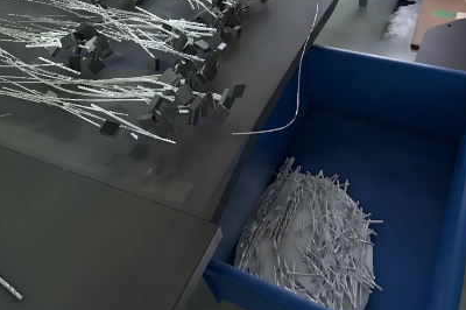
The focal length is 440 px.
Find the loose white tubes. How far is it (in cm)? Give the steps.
Pixel: (326, 262)
Edges: (255, 207), (372, 258)
Size in pixels = √((372 - 255)² + (258 - 207)²) = 128 px
True size ≈ 23.8 cm
Distance from the camera = focal length · true size / size in pixels = 440 · 23.8 / 128 = 81.8 cm
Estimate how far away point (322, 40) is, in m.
2.153
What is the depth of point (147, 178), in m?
0.685
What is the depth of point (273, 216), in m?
0.850
